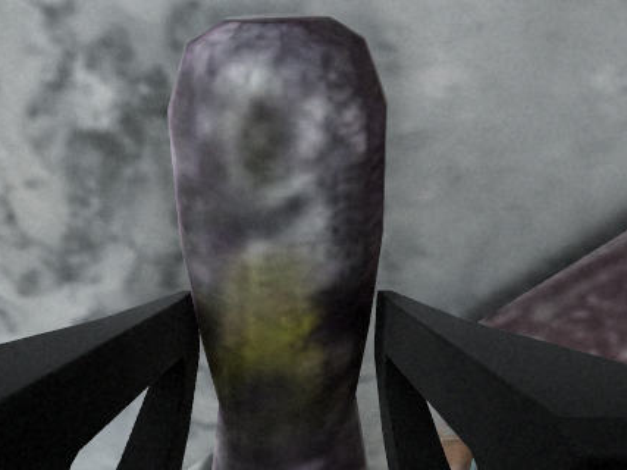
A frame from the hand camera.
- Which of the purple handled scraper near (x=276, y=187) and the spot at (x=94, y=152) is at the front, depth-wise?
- The purple handled scraper near (x=276, y=187) is closer to the camera.
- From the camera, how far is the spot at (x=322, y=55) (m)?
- About 0.085 m.
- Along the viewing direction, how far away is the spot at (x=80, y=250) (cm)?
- Depth: 15.2 cm.
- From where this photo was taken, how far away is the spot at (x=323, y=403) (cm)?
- Depth: 11.4 cm.
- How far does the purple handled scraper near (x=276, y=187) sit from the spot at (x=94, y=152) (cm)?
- Estimated: 6.9 cm.
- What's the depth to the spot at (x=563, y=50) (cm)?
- Looks like 13.2 cm.
